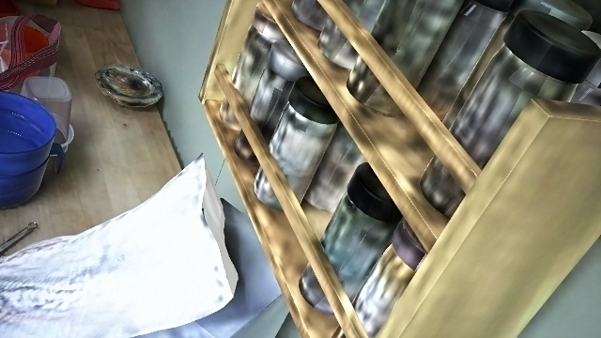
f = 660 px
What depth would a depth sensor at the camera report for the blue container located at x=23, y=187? ~67.3cm.
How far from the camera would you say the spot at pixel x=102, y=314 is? ~46.8cm.
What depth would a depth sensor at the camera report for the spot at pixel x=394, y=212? ~37.8cm.
